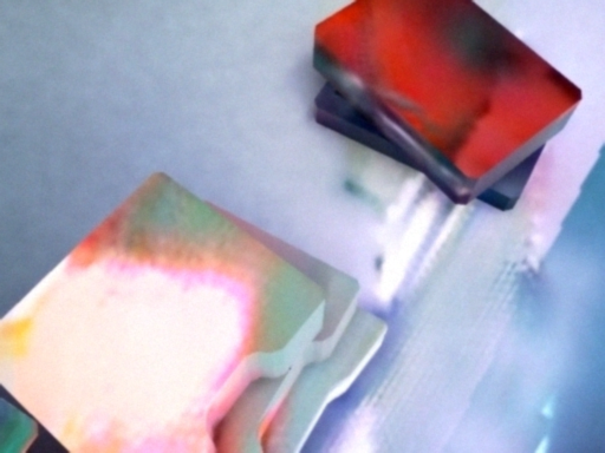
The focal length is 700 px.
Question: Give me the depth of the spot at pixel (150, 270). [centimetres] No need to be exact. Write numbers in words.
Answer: Thirty-seven centimetres.

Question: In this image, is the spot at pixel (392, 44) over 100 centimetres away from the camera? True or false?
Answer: False.

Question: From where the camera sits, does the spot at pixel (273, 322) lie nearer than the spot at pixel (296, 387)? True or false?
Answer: True.

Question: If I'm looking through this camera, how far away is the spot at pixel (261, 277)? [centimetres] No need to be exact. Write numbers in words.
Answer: Thirty-six centimetres.

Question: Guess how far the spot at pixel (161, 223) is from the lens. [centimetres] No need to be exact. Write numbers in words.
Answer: Thirty-eight centimetres.

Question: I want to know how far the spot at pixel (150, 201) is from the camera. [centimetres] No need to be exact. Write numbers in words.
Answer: Thirty-nine centimetres.

